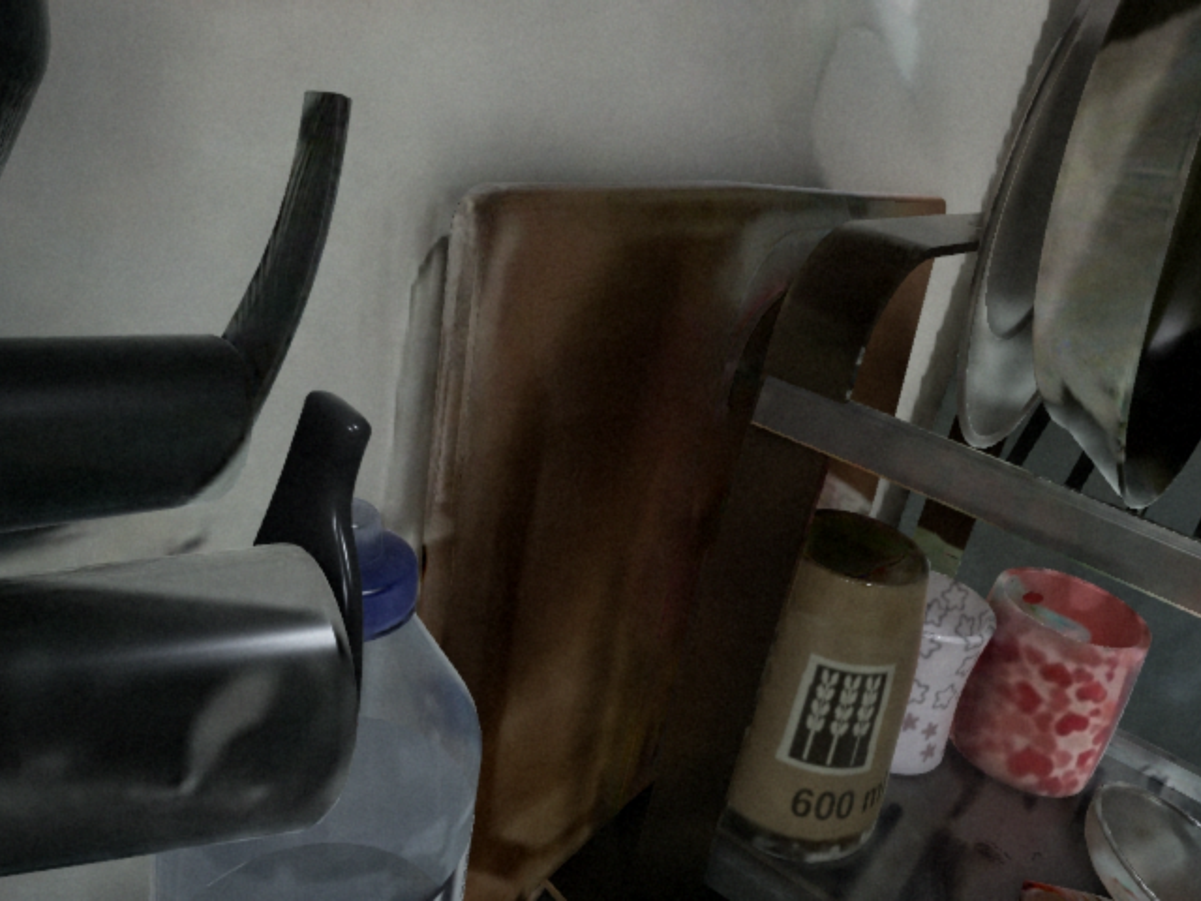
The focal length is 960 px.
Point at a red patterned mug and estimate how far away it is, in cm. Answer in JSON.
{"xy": [1064, 719], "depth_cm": 45.4}
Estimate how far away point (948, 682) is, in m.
0.450
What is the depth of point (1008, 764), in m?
0.471
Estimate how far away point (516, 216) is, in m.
0.252
